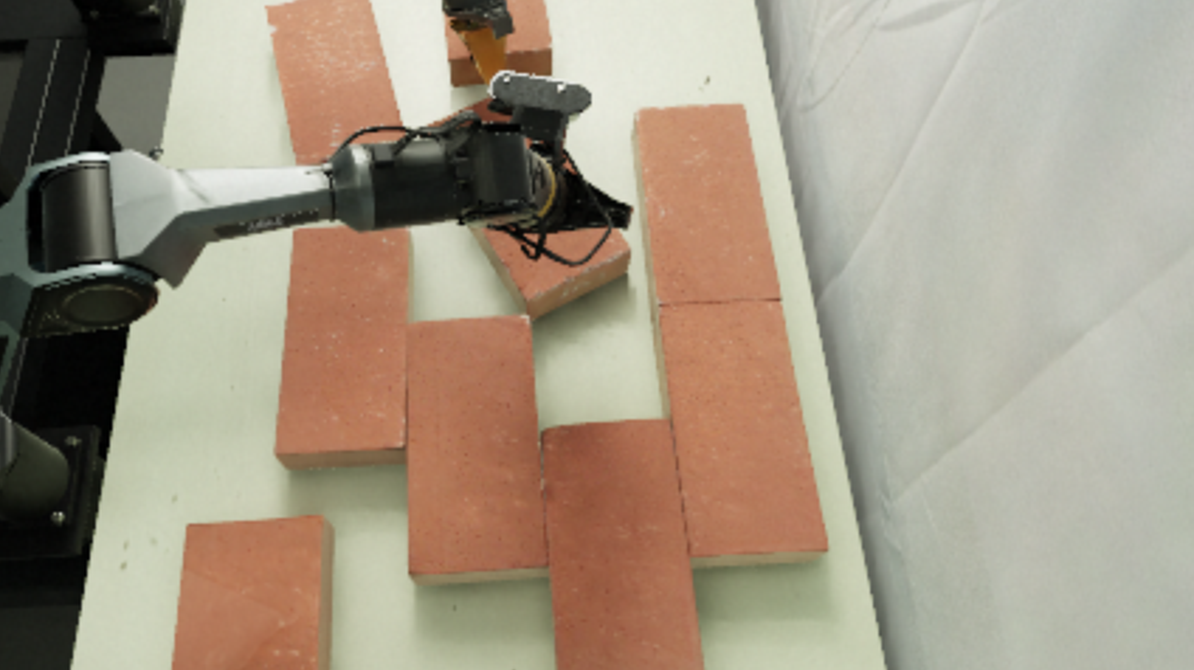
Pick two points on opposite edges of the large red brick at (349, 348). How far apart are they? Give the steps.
Physical span ≈ 11.5 cm
Edges: (284, 346), (405, 351)
Apparent span = √((405 − 284)² + (351 − 346)²) = 121 px
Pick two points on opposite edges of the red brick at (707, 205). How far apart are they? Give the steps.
Physical span ≈ 12.6 cm
Edges: (639, 217), (762, 197)
Apparent span = √((762 − 639)² + (217 − 197)²) = 125 px
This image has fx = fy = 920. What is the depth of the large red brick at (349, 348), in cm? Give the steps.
Depth = focal length × physical span ÷ apparent span = 920 × 11.5 ÷ 121 = 87.4 cm
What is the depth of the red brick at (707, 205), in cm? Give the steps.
Depth = focal length × physical span ÷ apparent span = 920 × 12.6 ÷ 125 = 92.7 cm
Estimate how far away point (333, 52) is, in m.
1.032
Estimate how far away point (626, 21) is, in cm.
111.0
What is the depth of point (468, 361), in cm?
86.2
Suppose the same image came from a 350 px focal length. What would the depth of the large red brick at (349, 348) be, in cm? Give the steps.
Depth = focal length × physical span ÷ apparent span = 350 × 11.5 ÷ 121 = 33.3 cm
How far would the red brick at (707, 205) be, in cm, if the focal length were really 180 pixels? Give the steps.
Depth = focal length × physical span ÷ apparent span = 180 × 12.6 ÷ 125 = 18.1 cm
